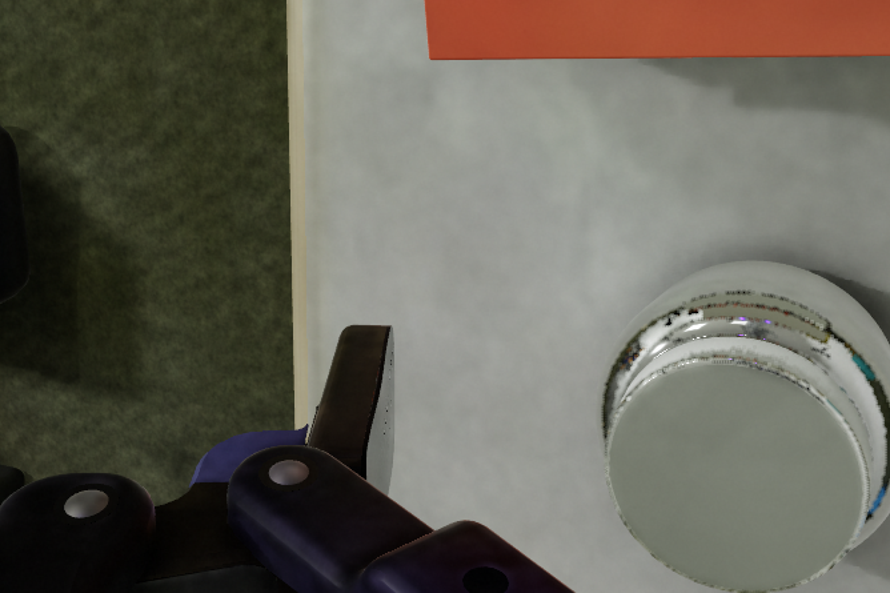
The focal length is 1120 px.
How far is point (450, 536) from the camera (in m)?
0.095
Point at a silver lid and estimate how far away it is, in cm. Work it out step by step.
Pixel: (740, 473)
Opposite edges: (603, 465), (871, 465)
Apparent size = 871 - 603 = 268 px
True size ≈ 6.3 cm
Distance from the camera = focal length × true size / apparent size = 1120 × 6.3 / 268 = 26.3 cm
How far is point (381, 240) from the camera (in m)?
0.354
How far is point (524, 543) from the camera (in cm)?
36.7
